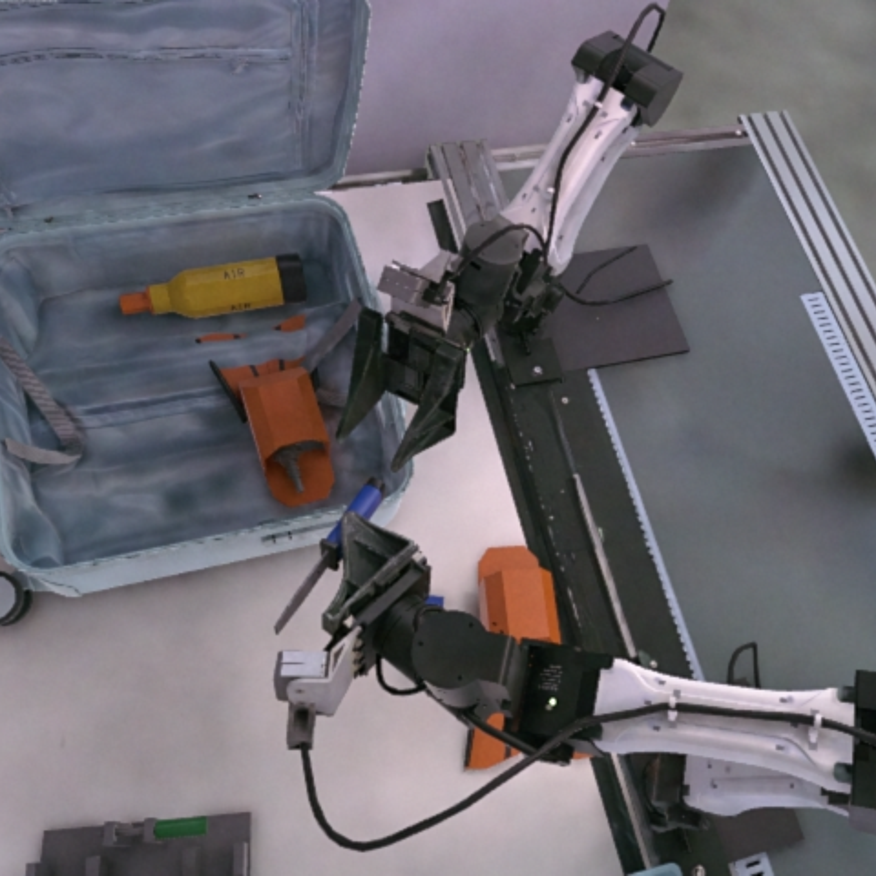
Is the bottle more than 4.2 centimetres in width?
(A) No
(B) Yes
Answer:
(B) Yes
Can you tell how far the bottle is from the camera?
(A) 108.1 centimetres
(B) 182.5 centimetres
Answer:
(A) 108.1 centimetres
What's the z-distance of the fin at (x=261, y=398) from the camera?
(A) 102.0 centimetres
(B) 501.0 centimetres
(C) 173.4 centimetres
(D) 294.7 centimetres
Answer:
(A) 102.0 centimetres
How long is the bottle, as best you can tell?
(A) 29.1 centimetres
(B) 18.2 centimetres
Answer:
(B) 18.2 centimetres
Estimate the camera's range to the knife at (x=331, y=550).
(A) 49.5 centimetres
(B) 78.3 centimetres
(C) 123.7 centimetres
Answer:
(B) 78.3 centimetres
